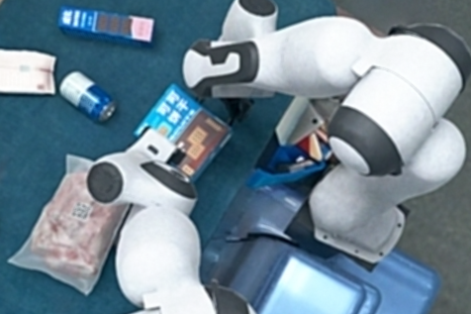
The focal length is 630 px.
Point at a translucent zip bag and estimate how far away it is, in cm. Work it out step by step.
Pixel: (64, 242)
Endpoints: (44, 208), (111, 245)
Size in the image = sqrt((111 - 44)^2 + (245 - 208)^2) = 77 px
Real size ≈ 16.1 cm
Distance from the camera = focal length * real size / size in the image = 630 * 16.1 / 77 = 131.7 cm
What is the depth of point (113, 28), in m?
1.446
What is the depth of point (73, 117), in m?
1.451
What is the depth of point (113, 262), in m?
1.400
